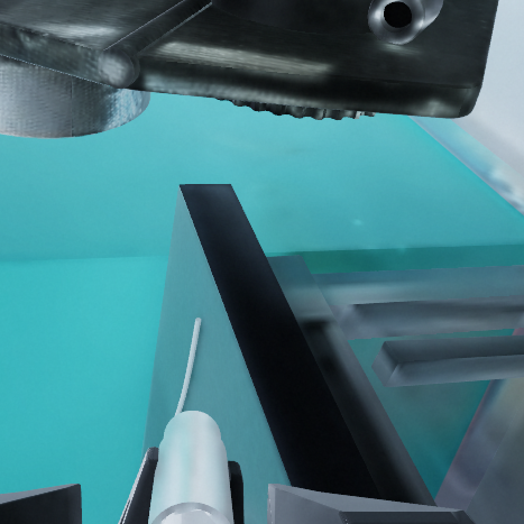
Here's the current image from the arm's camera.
1. Aligning with the spot at (215, 440). Lateral correction? Vertical correction in cm?
Right: 1.1 cm and up: 0.6 cm
2. Lateral shift needed to align the end effector with the spot at (191, 430) in cm?
Right: 0.4 cm
3. In the end effector frame, what up/down move lines me up with the spot at (191, 430) in cm?
Up: 0.9 cm
4. To reach the spot at (199, 413), how far do I go left or right, up or down, forward or back in cm?
Right: 0.6 cm, up: 0.8 cm and forward: 4.9 cm
